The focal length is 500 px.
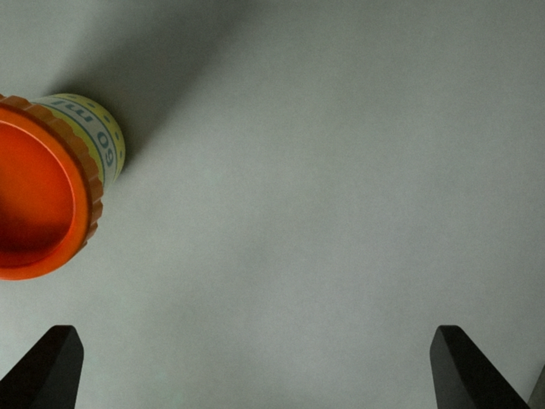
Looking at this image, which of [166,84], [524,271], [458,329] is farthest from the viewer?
[524,271]

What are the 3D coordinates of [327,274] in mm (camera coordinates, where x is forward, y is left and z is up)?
(200, -22, -28)

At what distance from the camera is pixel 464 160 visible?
183 millimetres

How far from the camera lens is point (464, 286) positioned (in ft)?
0.662

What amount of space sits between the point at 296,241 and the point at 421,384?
89mm

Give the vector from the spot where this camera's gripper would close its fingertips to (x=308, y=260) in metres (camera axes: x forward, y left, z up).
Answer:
(0.092, -0.018, 0.006)

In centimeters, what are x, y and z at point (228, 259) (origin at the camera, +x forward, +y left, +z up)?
(19.8, 1.8, -2.2)

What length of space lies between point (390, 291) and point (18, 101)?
14.9 centimetres

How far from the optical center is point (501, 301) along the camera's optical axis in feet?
0.670

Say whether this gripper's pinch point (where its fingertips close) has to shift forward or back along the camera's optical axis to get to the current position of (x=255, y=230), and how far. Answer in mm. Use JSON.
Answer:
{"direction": "forward", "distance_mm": 88}

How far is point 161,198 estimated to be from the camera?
189 millimetres

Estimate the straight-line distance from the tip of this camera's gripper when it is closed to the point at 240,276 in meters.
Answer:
0.095

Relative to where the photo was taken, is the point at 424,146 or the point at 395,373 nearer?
the point at 424,146

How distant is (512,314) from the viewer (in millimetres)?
206

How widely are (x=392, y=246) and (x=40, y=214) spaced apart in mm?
125

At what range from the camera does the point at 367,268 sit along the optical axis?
199 millimetres

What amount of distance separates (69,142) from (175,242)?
0.076 meters

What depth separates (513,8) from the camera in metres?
0.165

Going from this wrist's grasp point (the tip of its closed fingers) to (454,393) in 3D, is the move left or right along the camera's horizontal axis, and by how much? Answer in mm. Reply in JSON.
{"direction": "right", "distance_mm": 37}

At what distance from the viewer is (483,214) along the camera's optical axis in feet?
0.626

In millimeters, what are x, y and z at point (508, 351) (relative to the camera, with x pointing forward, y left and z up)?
(213, -100, -62)

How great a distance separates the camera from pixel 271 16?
0.166 meters

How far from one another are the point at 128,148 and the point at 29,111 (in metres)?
0.059

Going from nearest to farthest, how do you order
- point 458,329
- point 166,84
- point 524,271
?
point 458,329
point 166,84
point 524,271

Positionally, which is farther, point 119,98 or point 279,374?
point 279,374
